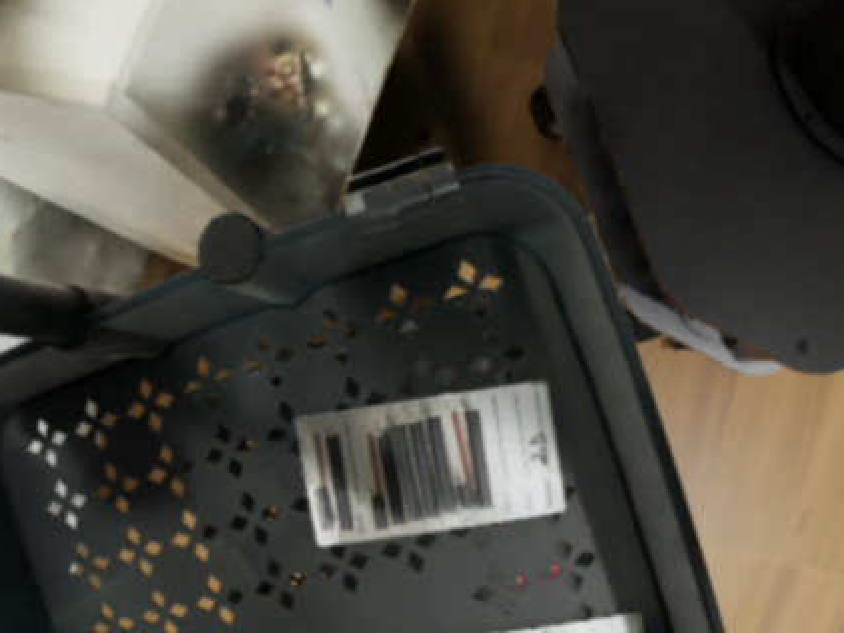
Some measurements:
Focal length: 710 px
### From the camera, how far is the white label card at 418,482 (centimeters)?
That's 26.6 centimeters.

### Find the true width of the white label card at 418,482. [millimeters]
51 millimeters

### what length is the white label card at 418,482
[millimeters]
Roughly 98 millimeters at its longest.

